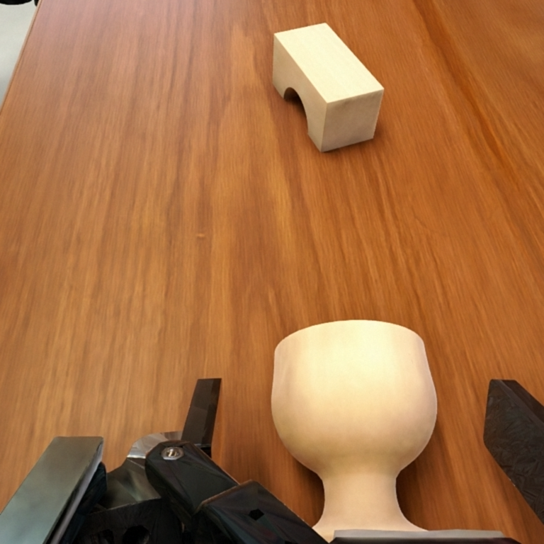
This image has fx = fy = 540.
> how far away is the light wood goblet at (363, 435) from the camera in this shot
14 centimetres
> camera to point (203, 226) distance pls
23 centimetres
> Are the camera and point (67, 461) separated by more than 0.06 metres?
yep
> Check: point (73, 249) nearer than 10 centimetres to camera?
nope
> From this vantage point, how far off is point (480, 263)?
22 centimetres
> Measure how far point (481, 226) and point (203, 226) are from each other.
12 centimetres
